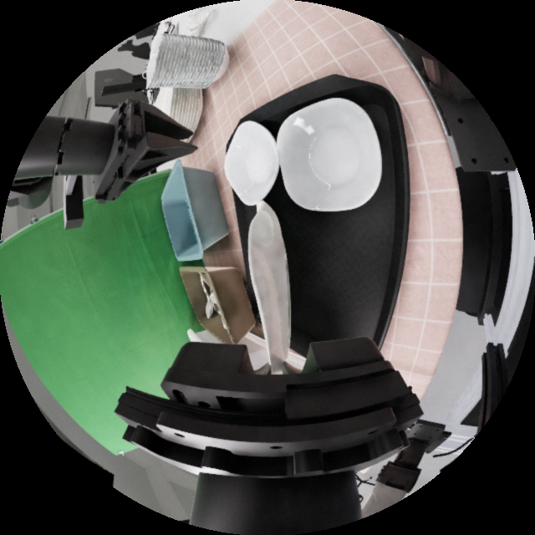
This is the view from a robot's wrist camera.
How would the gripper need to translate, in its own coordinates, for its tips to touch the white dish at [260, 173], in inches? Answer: 0.9 in to the left, 6.9 in up, 8.1 in forward
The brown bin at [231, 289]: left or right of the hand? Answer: left
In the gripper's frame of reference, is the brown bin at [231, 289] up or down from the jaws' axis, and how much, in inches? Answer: 2.7 in down
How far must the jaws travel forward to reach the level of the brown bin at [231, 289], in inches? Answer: 10.6 in
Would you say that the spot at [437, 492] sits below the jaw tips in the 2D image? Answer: yes
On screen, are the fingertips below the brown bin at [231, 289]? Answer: yes
